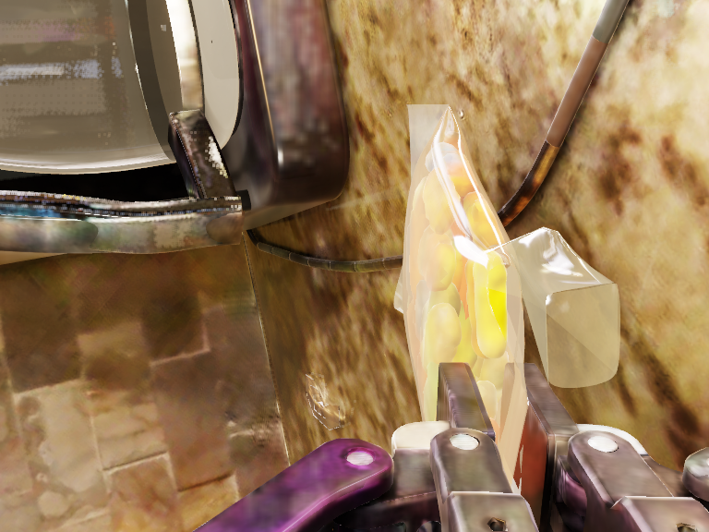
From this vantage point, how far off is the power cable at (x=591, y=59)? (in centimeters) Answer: 20.1
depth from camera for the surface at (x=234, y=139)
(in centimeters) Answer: 41.3
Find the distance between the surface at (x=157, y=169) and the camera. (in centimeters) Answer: 47.4
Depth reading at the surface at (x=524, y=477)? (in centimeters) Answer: 14.7
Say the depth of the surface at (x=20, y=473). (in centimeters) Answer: 51.0
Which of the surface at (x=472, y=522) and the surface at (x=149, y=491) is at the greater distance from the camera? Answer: surface at (x=149, y=491)
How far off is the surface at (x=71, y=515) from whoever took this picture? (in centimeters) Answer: 52.1
